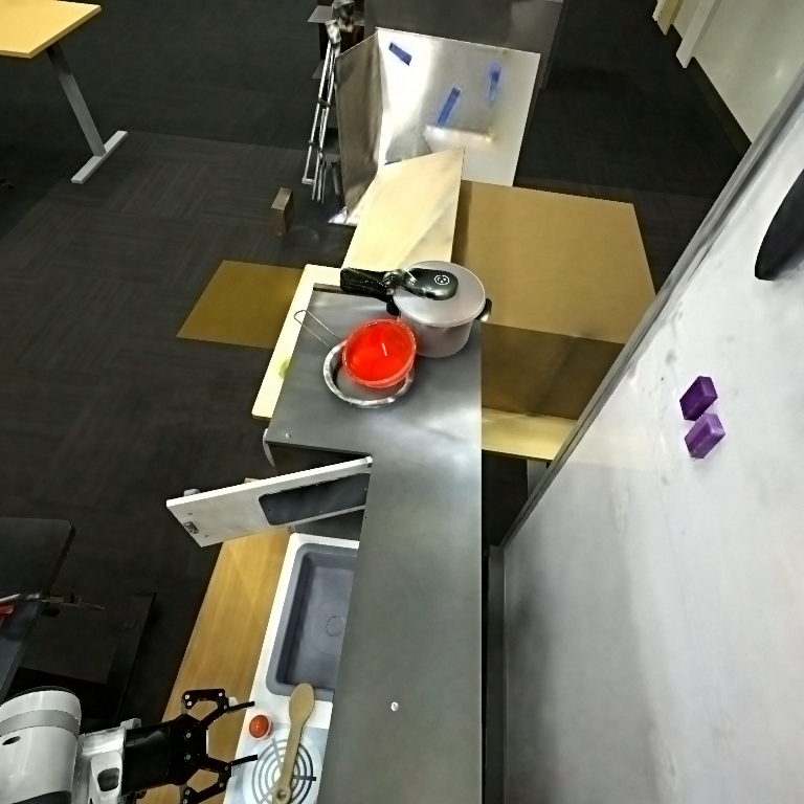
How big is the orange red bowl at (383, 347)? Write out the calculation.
Actual size ≈ 10.7 cm
Edge pixels: (342, 353), (415, 353)
Size in the image = 415 − 342 = 73 px
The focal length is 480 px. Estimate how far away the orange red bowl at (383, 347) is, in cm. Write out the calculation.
Distance = focal length × actual size ÷ size in the image = 480 × 10.7 ÷ 73 = 70.4 cm
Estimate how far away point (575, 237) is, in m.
1.324
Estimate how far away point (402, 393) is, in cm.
66.6
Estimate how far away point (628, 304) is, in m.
1.173
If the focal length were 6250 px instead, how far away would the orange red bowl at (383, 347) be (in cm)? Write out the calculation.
Distance = focal length × actual size ÷ size in the image = 6250 × 10.7 ÷ 73 = 916.1 cm
